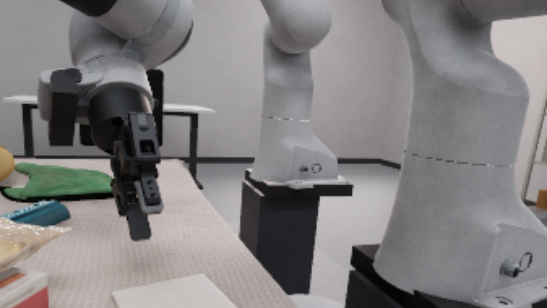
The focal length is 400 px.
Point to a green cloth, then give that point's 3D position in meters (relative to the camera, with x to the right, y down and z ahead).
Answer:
[78, 190], at (-0.347, 0.066, 0.696)

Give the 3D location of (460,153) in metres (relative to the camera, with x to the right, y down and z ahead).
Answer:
(0.179, 0.000, 0.383)

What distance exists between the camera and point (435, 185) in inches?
15.61

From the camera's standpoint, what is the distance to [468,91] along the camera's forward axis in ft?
1.234

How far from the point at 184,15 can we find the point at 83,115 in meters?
0.176

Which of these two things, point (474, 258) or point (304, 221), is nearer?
point (474, 258)

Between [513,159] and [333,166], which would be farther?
[333,166]

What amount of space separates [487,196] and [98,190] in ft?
2.030

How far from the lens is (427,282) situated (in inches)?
15.56

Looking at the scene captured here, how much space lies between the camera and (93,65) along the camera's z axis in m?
0.475

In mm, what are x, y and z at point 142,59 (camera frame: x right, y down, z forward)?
(-173, -123, 528)

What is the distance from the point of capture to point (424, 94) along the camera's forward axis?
408 millimetres

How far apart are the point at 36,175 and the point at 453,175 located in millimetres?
745

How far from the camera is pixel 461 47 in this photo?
0.407 m

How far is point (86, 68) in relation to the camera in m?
0.471

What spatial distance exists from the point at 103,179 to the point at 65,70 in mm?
377

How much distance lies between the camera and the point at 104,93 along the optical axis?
1.529ft

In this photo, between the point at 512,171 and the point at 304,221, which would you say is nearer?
the point at 512,171
